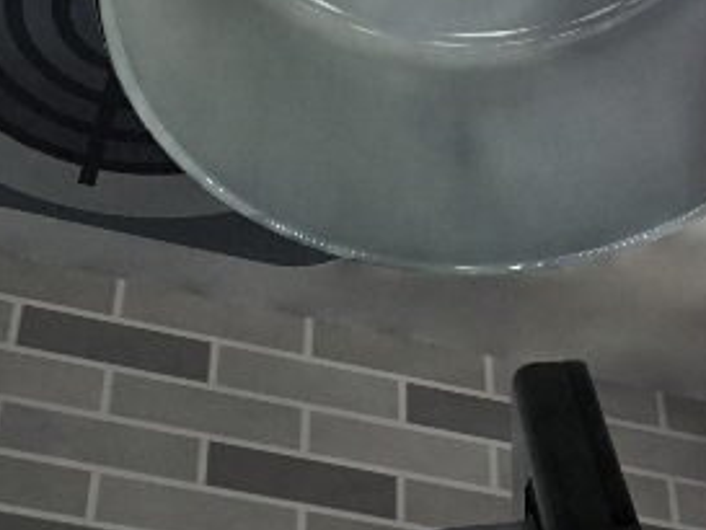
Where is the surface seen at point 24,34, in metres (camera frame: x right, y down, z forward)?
(-0.067, -0.047, 0.381)

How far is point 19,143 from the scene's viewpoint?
0.40 m

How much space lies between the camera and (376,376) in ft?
1.44

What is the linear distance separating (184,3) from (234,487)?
0.389 feet

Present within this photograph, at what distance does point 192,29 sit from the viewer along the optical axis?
33.7 centimetres

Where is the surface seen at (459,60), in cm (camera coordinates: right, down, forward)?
(2.2, -4.1, 37.5)

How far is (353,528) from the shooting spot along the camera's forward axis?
409mm

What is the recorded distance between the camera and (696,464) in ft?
1.49

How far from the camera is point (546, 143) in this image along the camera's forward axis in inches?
14.09

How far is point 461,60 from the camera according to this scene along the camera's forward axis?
37.5 cm

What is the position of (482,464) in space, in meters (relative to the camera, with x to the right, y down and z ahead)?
(0.030, 0.047, 0.432)

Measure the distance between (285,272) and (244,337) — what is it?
0.060 ft

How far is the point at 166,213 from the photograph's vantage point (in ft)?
1.38

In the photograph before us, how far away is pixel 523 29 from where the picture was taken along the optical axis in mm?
374
